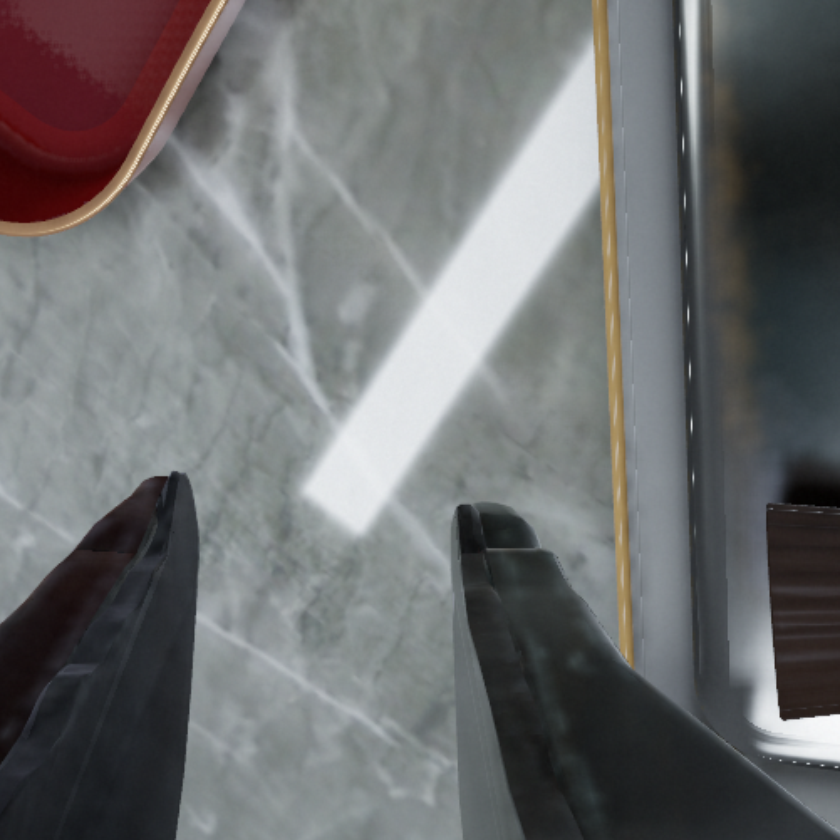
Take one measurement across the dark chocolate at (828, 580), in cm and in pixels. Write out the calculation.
True size: about 3.2 cm
Edges: (823, 506), (837, 713)
Size in pixels = sqrt((837 - 823)^2 + (713 - 506)^2) = 207 px
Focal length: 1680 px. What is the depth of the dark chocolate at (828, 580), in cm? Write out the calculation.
Distance from the camera = focal length * true size / size in pixels = 1680 * 3.2 / 207 = 26.0 cm
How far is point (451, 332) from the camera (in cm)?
29.0
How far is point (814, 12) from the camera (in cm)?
25.2
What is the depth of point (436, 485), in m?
0.299
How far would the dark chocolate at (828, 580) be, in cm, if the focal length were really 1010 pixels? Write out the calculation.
Distance from the camera = focal length * true size / size in pixels = 1010 * 3.2 / 207 = 15.6 cm
